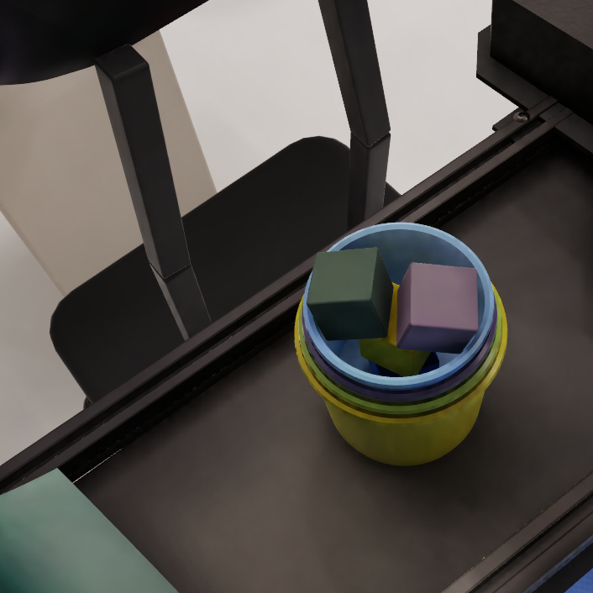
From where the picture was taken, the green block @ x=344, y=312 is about 31.7 cm away.
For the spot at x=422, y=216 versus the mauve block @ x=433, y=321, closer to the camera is the mauve block @ x=433, y=321.
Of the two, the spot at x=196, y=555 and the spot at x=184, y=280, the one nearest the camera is the spot at x=196, y=555.
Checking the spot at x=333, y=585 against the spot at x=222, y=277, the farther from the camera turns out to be the spot at x=222, y=277.
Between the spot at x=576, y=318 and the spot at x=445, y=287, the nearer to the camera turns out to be the spot at x=445, y=287.
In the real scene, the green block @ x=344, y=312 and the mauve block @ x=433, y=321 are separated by 3.3 cm, point to point.
